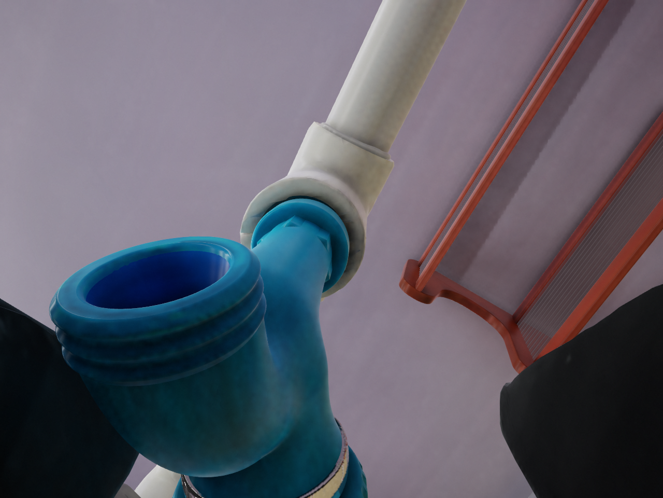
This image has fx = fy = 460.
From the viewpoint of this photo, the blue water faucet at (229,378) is 1.7 in away.
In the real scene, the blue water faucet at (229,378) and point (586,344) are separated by 2.0 in, point to point.
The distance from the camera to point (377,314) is 25.3 in.
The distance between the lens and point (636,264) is 21.7 in.
